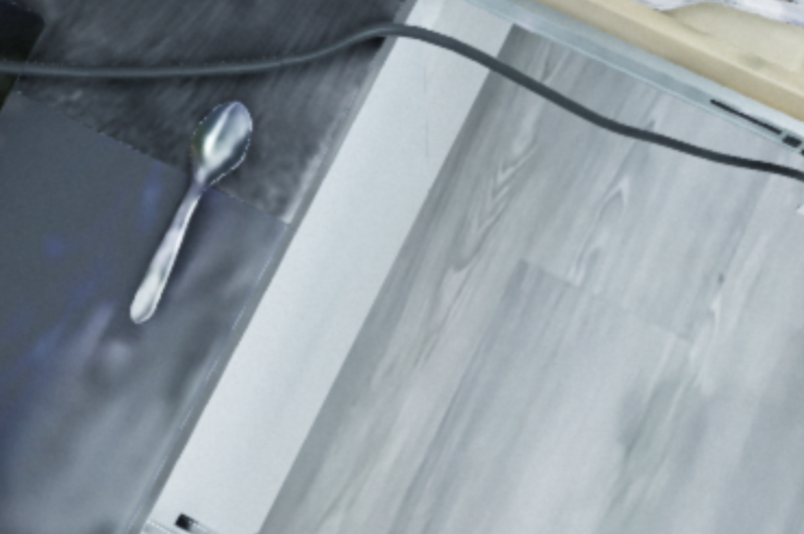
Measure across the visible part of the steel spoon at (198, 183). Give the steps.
Actual span ≈ 13.5 cm
Edges: (132, 317), (240, 102)
Apparent span = sqrt((240 - 132)^2 + (317 - 102)^2) = 241 px
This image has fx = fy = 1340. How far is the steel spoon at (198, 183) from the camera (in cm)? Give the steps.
Distance = focal length * actual span / apparent span = 1340 * 13.5 / 241 = 75.1 cm
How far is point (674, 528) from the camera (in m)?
1.536
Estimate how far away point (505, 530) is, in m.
1.539
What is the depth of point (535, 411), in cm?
157.1
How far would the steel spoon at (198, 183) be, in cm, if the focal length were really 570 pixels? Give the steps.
Distance = focal length * actual span / apparent span = 570 * 13.5 / 241 = 31.9 cm
